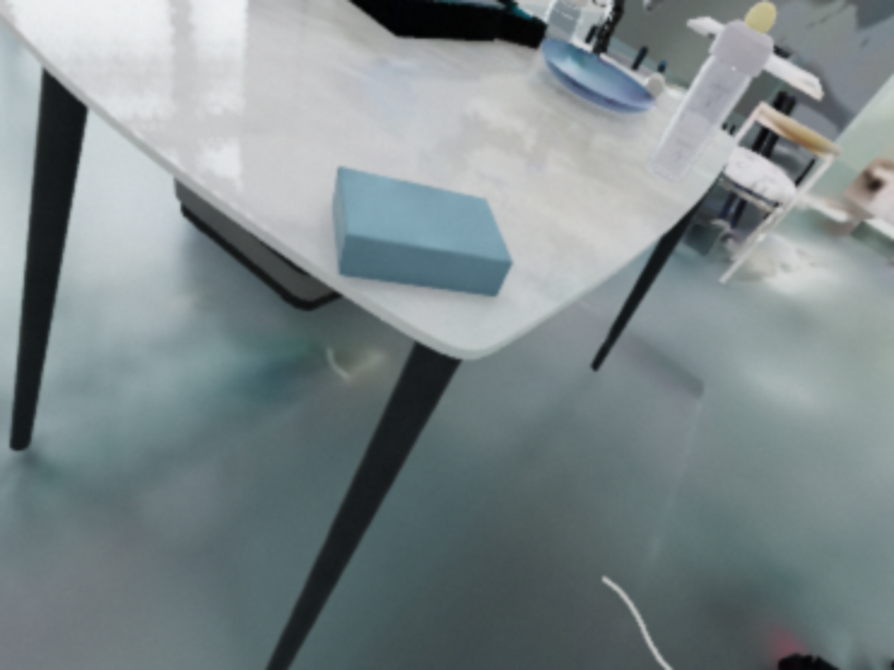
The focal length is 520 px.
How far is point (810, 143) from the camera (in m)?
2.041
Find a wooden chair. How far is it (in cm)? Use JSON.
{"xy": [743, 162], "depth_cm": 231.4}
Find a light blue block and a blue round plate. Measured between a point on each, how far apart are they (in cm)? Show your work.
Light blue block: at (442, 232), depth ≈ 41.5 cm
Blue round plate: at (574, 68), depth ≈ 104.7 cm
Difference in the image plane ≈ 57.6 cm
Depth difference = 104.7 - 41.5 = 63.2 cm
Total distance = √(difference in the image plane² + depth difference²) = √(57.6² + 63.2²) = 85.5 cm
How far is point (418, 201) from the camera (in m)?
0.433
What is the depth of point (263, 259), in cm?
132.0
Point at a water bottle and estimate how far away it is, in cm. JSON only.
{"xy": [675, 155], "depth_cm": 78.0}
